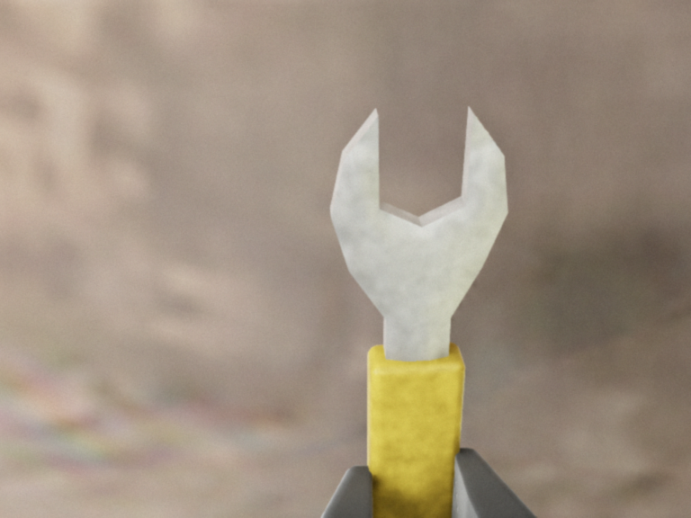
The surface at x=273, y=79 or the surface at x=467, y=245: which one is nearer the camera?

The surface at x=467, y=245.

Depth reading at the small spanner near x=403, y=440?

Approx. 108 mm.

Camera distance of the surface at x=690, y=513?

Approx. 199 mm.

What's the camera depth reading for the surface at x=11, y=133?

Approx. 159 mm.

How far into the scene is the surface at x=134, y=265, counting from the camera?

Approx. 171 mm.

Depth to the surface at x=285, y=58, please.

Approx. 151 mm.

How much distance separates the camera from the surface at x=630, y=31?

Approx. 147 mm.

